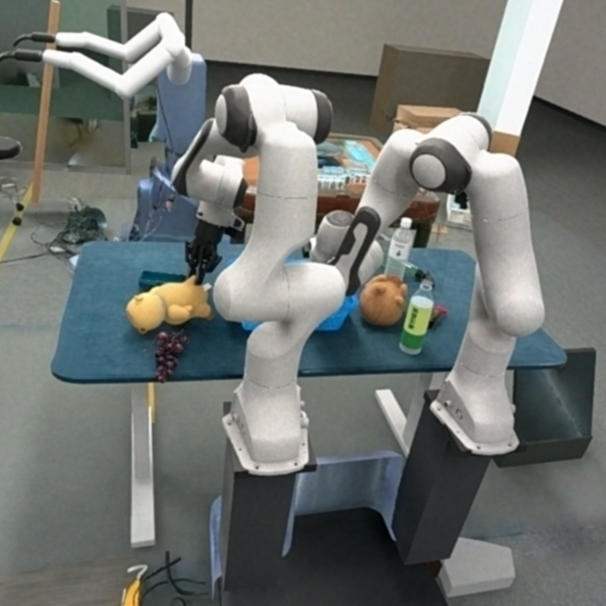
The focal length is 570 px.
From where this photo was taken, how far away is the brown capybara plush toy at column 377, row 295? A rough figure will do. 1.6 metres
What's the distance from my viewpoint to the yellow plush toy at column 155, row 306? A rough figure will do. 1.5 metres
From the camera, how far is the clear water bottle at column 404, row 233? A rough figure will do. 1.8 metres
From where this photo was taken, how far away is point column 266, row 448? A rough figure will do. 1.1 metres
